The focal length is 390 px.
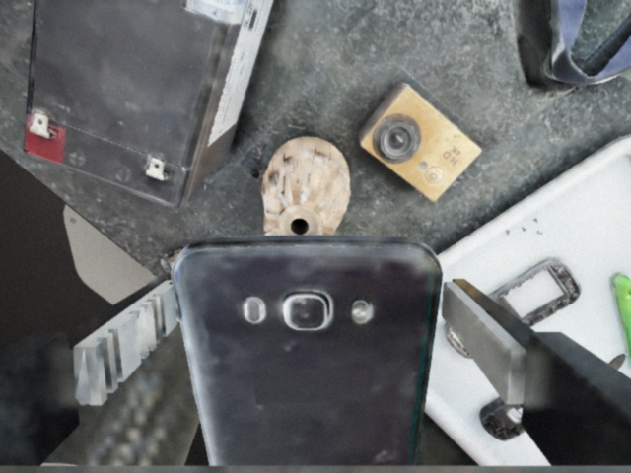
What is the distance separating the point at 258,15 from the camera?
18.5 cm

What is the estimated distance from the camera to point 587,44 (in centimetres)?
22.2

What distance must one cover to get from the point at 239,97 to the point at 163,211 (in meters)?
0.108

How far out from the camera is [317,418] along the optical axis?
0.420 ft

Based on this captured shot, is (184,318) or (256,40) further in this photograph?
(256,40)

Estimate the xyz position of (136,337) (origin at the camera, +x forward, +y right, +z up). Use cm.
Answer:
(9.0, -4.0, -2.3)

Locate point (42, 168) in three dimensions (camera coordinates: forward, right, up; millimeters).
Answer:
(267, -182, 45)

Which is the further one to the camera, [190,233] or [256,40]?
[190,233]

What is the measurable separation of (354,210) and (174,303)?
17.9cm

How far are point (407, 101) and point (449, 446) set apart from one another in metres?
0.335

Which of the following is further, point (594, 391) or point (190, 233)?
point (190, 233)

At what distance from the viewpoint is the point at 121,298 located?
94.3 cm

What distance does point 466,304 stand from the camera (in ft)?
0.310

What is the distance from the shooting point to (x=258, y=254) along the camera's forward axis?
10.4 cm

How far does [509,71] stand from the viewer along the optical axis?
0.230 metres

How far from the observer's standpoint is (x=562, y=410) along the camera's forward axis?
5.9cm

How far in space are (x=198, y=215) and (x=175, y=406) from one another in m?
0.270
